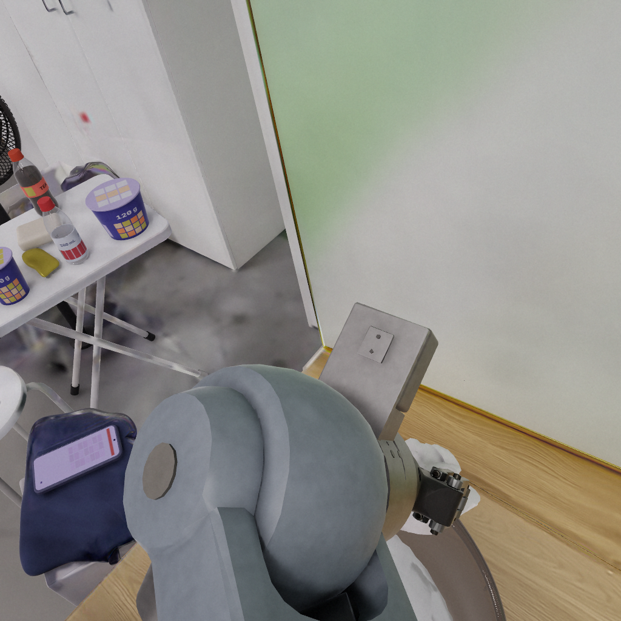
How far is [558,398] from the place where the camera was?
0.764m

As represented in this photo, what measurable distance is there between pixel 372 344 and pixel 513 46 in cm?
36.3

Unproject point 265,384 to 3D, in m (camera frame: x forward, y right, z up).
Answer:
(0.198, -0.016, -0.027)

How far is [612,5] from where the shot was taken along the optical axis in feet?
1.400

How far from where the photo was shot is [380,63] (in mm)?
571

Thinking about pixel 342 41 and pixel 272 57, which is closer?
pixel 342 41

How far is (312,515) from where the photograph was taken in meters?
0.177

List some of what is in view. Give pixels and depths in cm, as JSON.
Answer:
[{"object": "olive-yellow curved block", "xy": [32, 261], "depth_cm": 135.6}, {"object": "food tub", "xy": [116, 196], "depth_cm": 133.6}, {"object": "water bottle", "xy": [72, 239], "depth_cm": 130.2}, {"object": "purple smartphone", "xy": [67, 456], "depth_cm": 101.1}]

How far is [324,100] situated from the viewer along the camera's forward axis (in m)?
0.642

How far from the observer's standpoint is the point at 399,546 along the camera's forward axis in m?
0.681

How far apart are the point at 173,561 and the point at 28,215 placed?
160.1 centimetres

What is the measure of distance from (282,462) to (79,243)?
1.285 metres

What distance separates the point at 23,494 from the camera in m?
1.006

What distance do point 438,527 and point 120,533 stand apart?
0.725m

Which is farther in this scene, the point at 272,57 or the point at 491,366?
the point at 491,366

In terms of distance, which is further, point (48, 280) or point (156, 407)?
point (48, 280)

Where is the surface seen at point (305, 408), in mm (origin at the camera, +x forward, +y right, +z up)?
(193, -2, -34)

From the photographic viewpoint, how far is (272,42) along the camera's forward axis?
62.7cm
